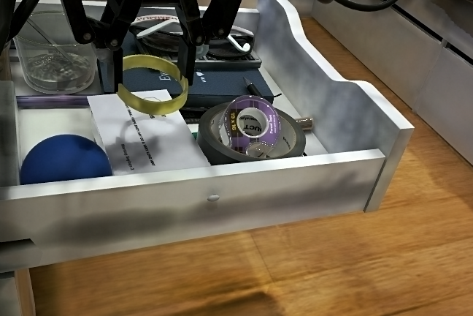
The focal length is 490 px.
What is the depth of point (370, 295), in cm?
102.5
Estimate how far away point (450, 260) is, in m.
1.16
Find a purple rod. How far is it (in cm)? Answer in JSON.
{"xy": [50, 98], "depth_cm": 48.1}
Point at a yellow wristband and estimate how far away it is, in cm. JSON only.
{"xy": [159, 110], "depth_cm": 37.8}
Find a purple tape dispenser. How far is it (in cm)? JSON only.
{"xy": [263, 140], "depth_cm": 44.1}
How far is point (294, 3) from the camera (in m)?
2.12
